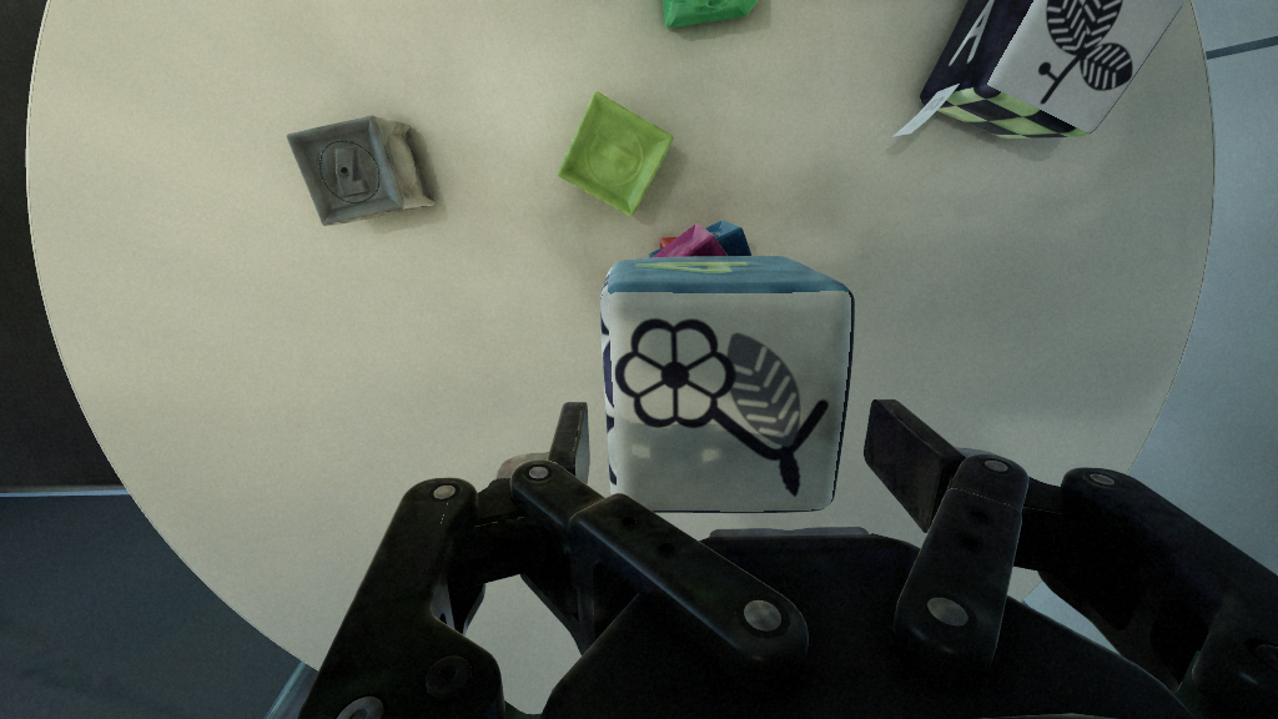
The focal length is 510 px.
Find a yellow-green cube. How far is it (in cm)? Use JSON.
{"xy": [618, 147], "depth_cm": 31.4}
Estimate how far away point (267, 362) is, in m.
0.41
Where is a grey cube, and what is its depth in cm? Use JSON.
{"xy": [328, 160], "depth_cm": 31.4}
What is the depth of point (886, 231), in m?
0.39
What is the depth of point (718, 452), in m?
0.17
